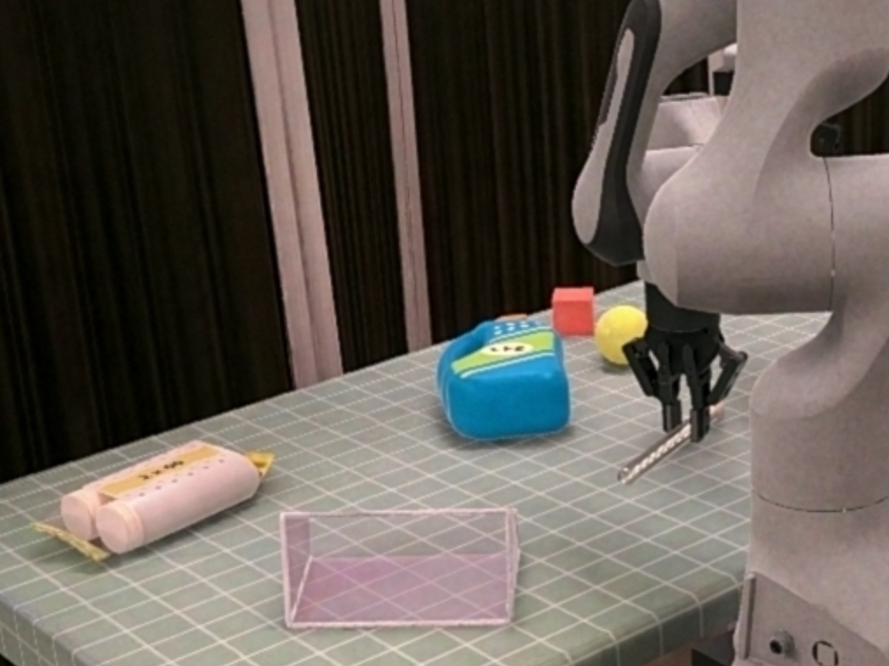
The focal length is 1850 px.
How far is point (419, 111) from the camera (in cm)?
266.6
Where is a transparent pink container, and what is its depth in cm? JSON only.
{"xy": [426, 586], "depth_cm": 161.3}
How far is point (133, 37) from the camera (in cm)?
209.7
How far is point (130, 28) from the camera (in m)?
2.093
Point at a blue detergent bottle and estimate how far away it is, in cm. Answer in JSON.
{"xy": [527, 380], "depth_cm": 189.4}
